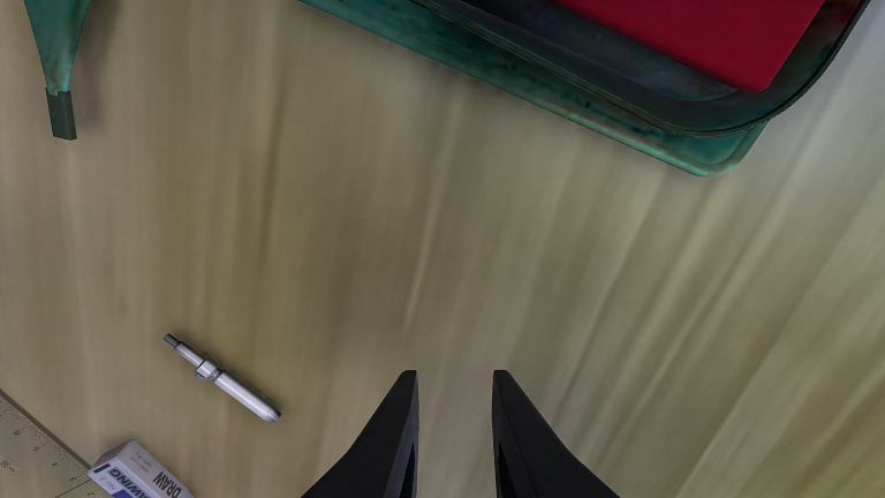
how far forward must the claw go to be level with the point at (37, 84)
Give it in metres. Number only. 0.067
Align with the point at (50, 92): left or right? left
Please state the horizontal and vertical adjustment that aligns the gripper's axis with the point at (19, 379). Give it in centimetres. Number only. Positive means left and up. 17.0, -5.5
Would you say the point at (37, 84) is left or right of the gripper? left
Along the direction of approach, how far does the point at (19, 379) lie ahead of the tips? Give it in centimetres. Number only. 5.9
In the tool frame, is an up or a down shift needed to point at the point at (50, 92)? up
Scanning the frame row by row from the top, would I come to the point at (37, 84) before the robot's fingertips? yes
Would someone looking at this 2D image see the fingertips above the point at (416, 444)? yes
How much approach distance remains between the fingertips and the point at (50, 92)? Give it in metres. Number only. 0.050
